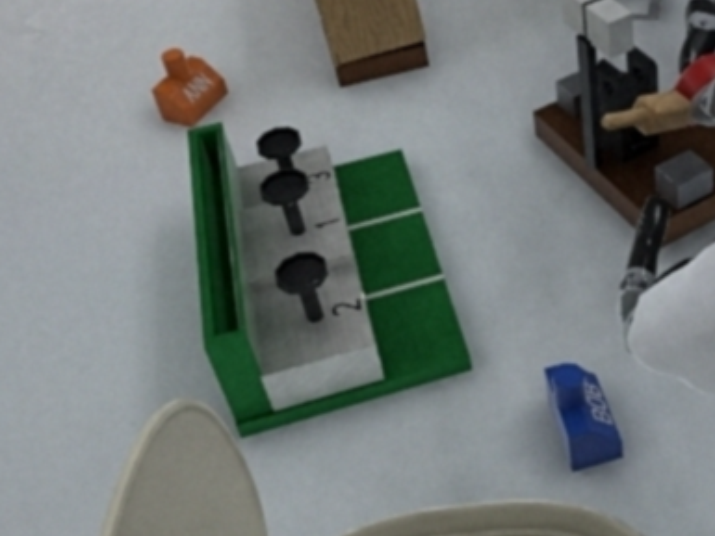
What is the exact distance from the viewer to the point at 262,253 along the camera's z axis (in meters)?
0.565

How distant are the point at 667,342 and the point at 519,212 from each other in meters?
0.289

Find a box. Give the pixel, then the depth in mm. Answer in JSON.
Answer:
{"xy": [377, 39], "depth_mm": 708}

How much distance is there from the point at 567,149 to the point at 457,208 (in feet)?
0.239

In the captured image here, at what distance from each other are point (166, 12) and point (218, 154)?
0.867ft

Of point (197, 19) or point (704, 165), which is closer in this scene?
point (704, 165)

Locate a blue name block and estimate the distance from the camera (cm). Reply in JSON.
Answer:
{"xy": [578, 416], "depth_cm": 47.3}

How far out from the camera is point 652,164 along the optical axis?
23.13 inches

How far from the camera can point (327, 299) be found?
1.779ft

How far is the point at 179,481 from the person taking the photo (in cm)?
28.0

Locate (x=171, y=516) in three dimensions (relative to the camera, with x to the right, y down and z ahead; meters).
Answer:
(-0.042, 0.057, 0.274)

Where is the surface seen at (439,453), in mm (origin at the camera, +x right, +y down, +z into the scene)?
(39, 84, 509)

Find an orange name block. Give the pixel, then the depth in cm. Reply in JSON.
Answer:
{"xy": [197, 89], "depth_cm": 72.9}

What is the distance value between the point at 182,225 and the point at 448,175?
157 mm

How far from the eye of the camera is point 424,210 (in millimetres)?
627

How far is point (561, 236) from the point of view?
59.0 cm

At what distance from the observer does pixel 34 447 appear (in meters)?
0.564

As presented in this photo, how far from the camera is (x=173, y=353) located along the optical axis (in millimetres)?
589
